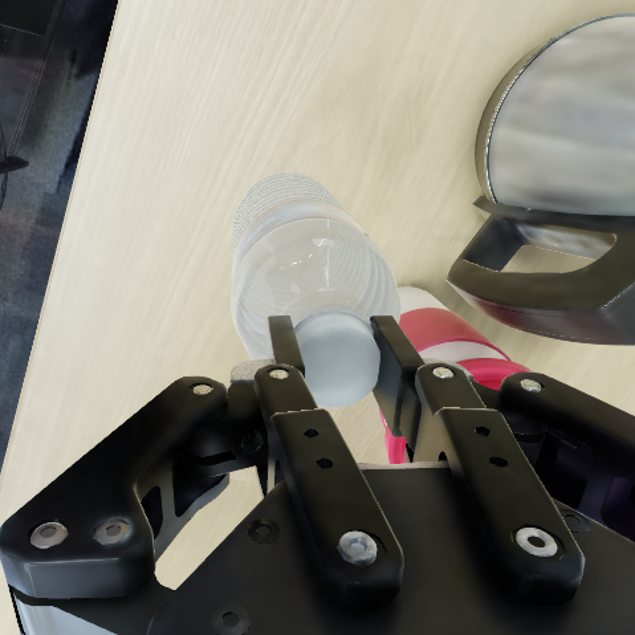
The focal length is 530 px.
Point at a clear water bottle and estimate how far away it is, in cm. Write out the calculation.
Position in the image: (310, 249)
Opposite edges: (232, 276), (371, 239)
Apparent size = √((371 - 232)² + (276 - 239)²) = 144 px
Real size ≈ 5.3 cm
Depth = focal length · real size / apparent size = 530 · 5.3 / 144 = 19.5 cm
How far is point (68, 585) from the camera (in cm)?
7.8
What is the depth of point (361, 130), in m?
0.373
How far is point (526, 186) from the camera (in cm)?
31.7
